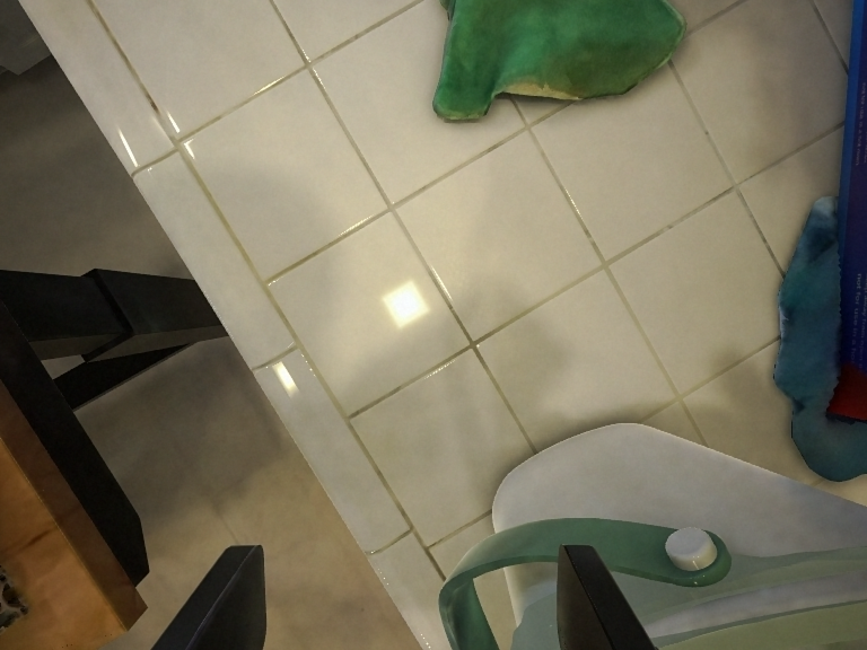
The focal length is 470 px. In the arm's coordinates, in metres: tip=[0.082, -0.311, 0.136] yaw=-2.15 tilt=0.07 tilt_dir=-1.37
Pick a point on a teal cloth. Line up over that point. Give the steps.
Teal cloth: at (813, 378)
Spot straight below the gripper: (411, 386)
Error right in the image ≈ 0.285 m
Error up in the image ≈ 0.005 m
Image right, in the arm's axes = (cos(yaw), sin(yaw)) = (cos(-2.15), sin(-2.15)) = (-0.547, -0.837)
Image up, in the arm's axes = (-sin(yaw), cos(yaw)) = (0.837, -0.547)
Move = error right × image right + error up × image up = 0.285 × (-0.547, -0.837) + 0.005 × (0.837, -0.547) = (-0.152, -0.241) m
Goal = tip + move = (0.082, -0.311) + (-0.152, -0.241) = (-0.070, -0.552) m
Distance to move = √((-0.152)² + (-0.241)²) = 0.285 m
Lined up before moving (within 0.02 m)? 0.285 ≥ 0.02, so no
